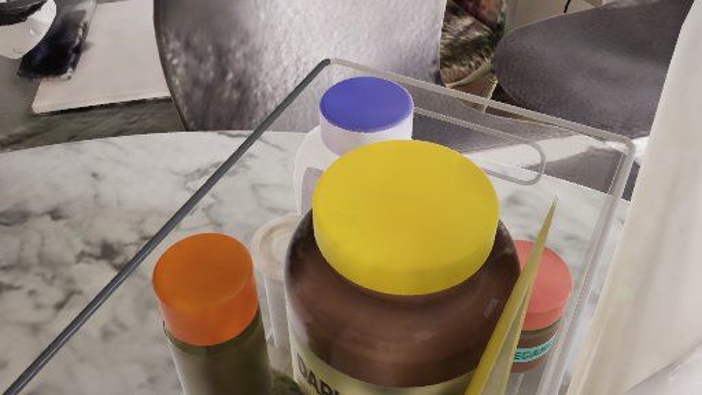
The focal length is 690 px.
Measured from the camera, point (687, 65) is 7.3 in away.
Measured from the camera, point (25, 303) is 15.2 in away.
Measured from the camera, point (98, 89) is 39.2 in away.
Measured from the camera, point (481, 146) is 36.6 in away.
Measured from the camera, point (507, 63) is 41.1 in away.
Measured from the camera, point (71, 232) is 16.7 in away.
